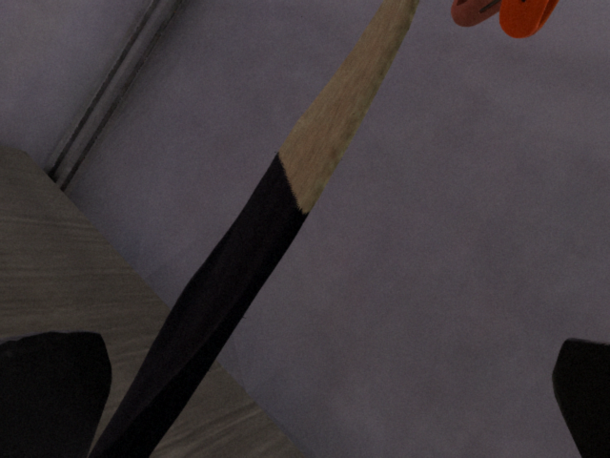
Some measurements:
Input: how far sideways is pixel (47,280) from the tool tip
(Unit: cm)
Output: 22 cm left
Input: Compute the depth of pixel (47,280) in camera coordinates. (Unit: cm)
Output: approximately 45 cm
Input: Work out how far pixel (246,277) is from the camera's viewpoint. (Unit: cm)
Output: approximately 12 cm
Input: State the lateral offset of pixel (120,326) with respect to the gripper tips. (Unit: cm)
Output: 16 cm left
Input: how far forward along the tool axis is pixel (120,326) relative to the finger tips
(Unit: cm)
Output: approximately 26 cm
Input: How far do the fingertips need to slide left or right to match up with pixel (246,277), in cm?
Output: 2 cm left
